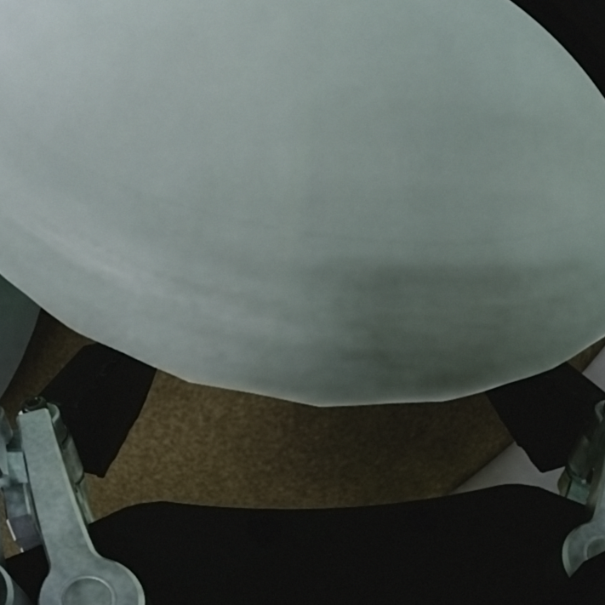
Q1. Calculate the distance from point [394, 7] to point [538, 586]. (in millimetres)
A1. About 76 millimetres apart.

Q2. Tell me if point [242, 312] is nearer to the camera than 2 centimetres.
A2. no

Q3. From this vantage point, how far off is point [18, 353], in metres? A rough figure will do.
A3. Somewhere near 0.24 metres.

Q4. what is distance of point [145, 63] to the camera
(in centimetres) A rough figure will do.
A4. The depth is 4 centimetres.

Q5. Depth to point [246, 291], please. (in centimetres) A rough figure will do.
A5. It's roughly 3 centimetres from the lens.

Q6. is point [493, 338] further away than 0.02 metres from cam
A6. yes

